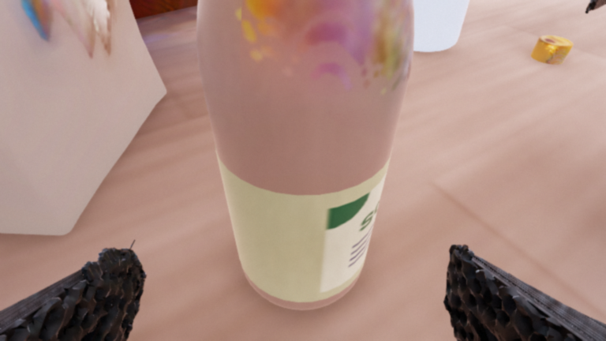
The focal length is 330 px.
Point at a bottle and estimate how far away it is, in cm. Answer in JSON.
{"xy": [334, 81], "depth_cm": 7.3}
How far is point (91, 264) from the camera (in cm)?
7.7
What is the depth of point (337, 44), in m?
0.07
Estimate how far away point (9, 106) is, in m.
0.14
